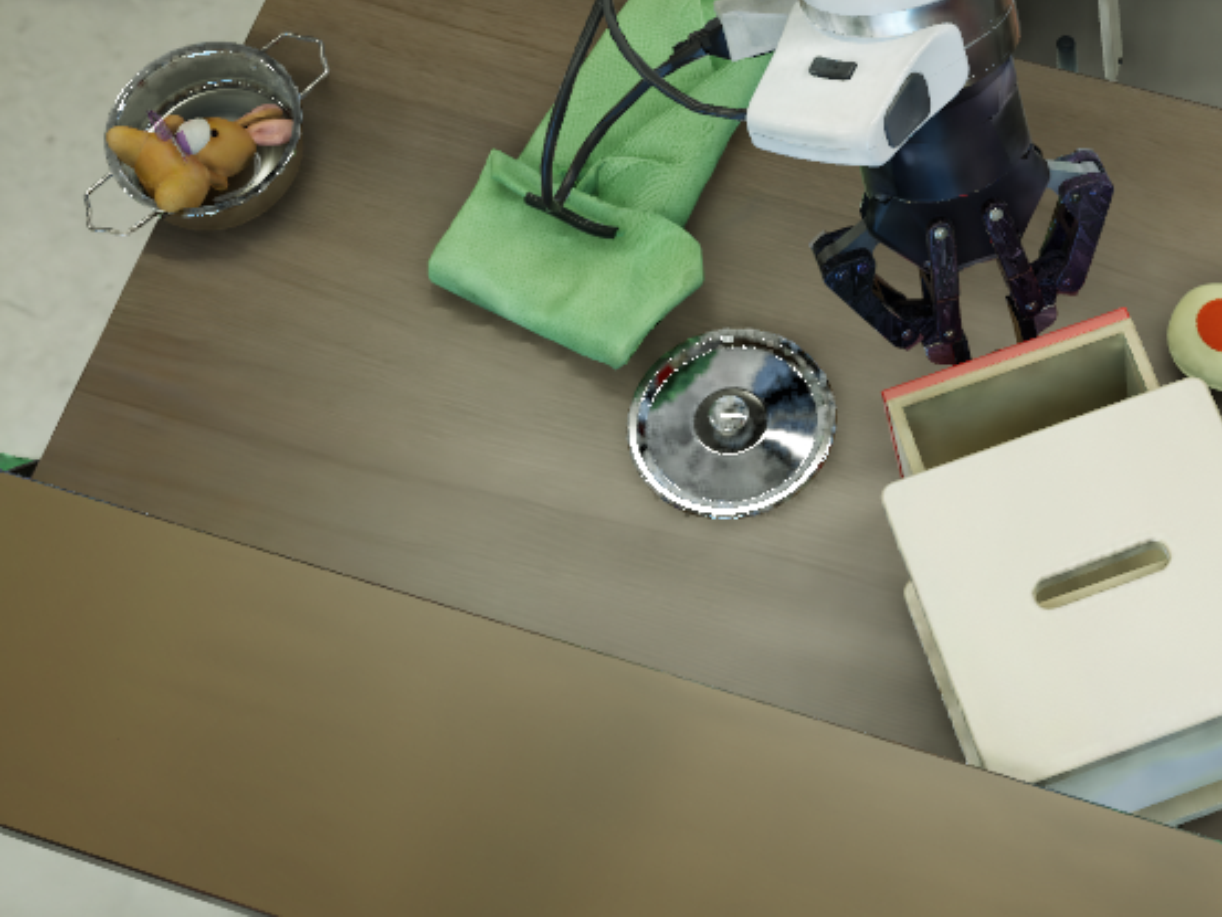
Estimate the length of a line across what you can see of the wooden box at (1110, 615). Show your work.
Physical size: about 22.2 cm
Opposite edges: (1012, 344), (1186, 821)
Size in the image = sqrt((1186 - 1012)^2 + (821 - 344)^2) = 508 px
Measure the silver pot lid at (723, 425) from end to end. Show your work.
Physical size: about 9.9 cm
Opposite edges: (628, 444), (835, 403)
Size in the image = sqrt((835 - 628)^2 + (444 - 403)^2) = 211 px
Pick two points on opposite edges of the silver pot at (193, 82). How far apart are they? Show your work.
Physical size: about 9.8 cm
Opposite edges: (200, 42), (213, 229)
Size in the image = sqrt((213 - 200)^2 + (229 - 42)^2) = 187 px
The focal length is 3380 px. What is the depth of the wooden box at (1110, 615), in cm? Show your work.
Depth = focal length * physical size / size in the image = 3380 * 22.2 / 508 = 147.7 cm
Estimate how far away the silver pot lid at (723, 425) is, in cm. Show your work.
Depth = focal length * physical size / size in the image = 3380 * 9.9 / 211 = 158.6 cm
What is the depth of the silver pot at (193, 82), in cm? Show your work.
Depth = focal length * physical size / size in the image = 3380 * 9.8 / 187 = 177.1 cm
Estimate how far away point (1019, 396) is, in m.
1.503
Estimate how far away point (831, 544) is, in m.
1.558
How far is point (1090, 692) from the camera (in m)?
1.395
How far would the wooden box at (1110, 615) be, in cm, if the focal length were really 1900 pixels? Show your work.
Depth = focal length * physical size / size in the image = 1900 * 22.2 / 508 = 83.0 cm
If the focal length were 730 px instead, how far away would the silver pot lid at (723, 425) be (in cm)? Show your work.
Depth = focal length * physical size / size in the image = 730 * 9.9 / 211 = 34.3 cm
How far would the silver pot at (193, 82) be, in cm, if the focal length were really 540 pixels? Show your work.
Depth = focal length * physical size / size in the image = 540 * 9.8 / 187 = 28.3 cm
